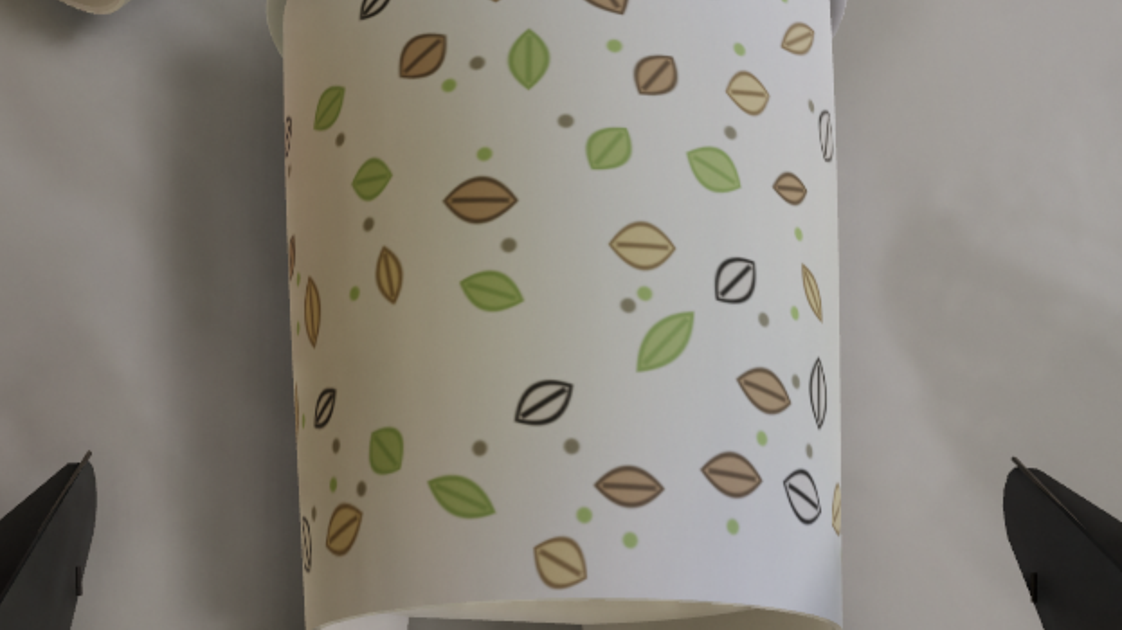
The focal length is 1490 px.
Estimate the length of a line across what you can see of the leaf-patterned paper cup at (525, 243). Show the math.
True size ~ 5.6 cm
Endpoints: (288, 243), (836, 243)
Size in pixels = 836 - 288 = 548 px
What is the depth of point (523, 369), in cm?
13.3
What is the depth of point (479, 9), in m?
0.144
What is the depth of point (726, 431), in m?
0.134
